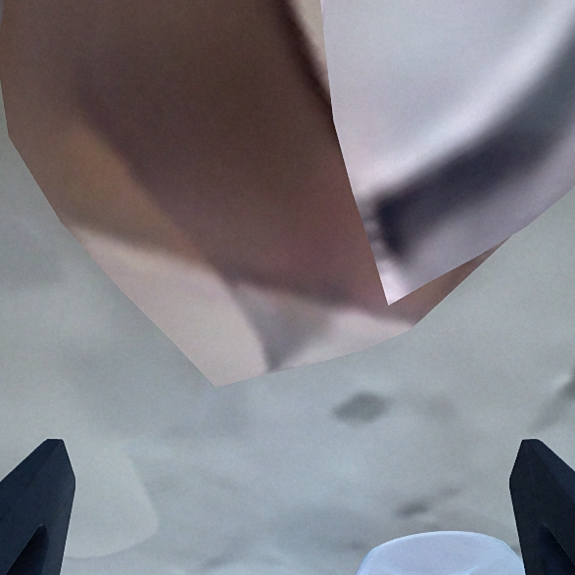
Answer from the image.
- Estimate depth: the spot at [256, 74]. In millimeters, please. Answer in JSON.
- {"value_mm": 111}
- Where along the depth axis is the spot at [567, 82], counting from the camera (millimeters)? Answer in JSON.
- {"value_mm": 84}
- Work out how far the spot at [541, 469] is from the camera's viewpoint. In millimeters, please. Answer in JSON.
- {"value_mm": 110}
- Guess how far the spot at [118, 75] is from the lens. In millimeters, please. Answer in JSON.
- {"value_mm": 111}
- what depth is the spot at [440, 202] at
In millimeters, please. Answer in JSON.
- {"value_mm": 98}
